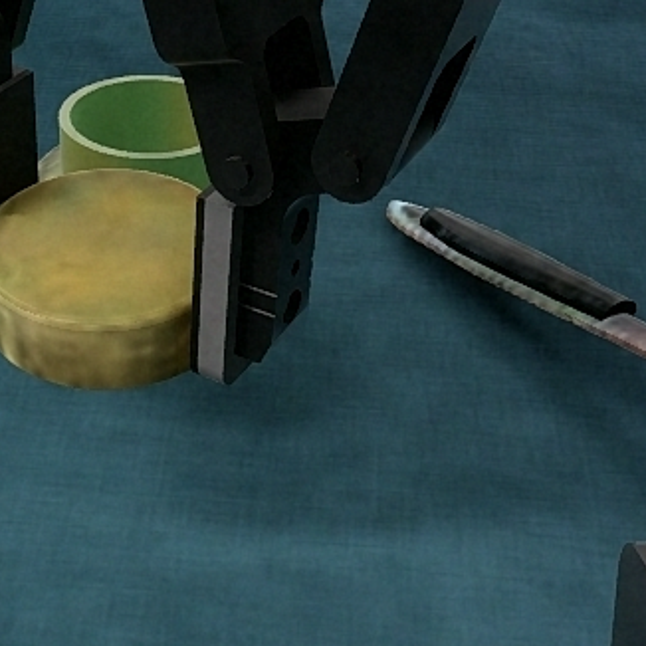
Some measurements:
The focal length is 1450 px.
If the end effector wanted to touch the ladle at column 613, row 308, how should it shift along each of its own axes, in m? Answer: 0.090 right, 0.014 down and 0.197 forward
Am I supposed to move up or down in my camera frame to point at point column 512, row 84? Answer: up
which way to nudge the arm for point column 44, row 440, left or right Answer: left
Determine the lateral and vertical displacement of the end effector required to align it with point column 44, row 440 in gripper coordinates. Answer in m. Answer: 0.042 left and 0.040 down
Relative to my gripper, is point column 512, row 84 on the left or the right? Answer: right
